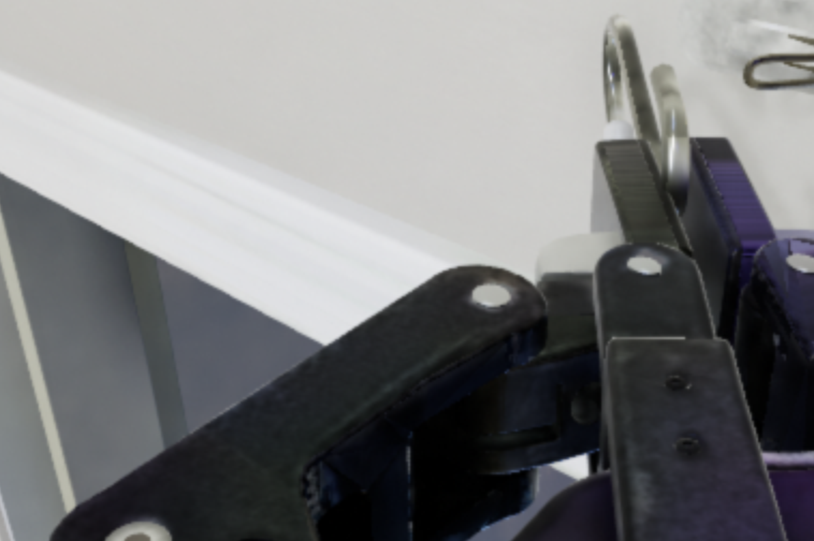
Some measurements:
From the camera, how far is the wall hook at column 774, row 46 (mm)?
222
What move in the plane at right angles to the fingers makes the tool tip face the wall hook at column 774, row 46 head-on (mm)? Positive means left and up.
[-33, 7]
